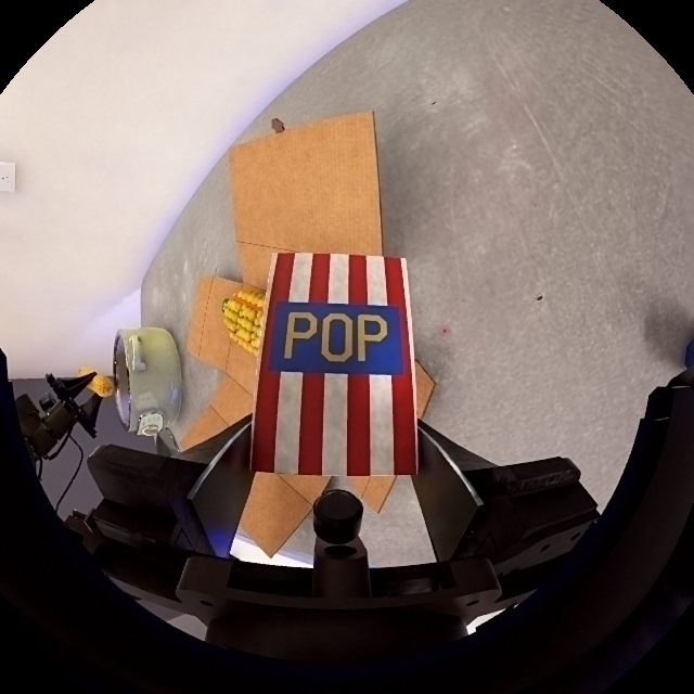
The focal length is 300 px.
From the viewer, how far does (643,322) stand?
14.6 cm

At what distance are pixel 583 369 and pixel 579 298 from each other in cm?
5.6

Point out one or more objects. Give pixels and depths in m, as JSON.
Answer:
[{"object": "cob", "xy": [248, 299], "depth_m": 0.349}, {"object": "striped container", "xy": [315, 421], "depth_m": 0.106}, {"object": "electric pot", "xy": [151, 388], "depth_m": 0.523}]

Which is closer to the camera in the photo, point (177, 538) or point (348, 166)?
point (177, 538)

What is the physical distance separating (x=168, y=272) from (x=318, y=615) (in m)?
0.84

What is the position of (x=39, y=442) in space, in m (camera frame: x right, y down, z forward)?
(-0.554, 0.173, 0.303)

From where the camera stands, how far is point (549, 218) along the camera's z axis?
0.19 meters

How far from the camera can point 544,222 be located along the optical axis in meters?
0.19

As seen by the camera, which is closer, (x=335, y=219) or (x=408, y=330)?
(x=408, y=330)

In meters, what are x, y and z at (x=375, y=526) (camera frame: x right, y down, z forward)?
(0.033, 0.205, 0.294)

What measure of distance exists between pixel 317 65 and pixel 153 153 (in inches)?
15.28

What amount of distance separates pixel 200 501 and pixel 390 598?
2.35 inches

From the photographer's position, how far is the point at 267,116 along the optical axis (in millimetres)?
435

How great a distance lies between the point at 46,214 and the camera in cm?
41.4

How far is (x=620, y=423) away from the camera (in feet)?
0.51

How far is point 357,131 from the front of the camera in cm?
19.9

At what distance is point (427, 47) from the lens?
237 mm

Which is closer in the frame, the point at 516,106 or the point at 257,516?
the point at 516,106
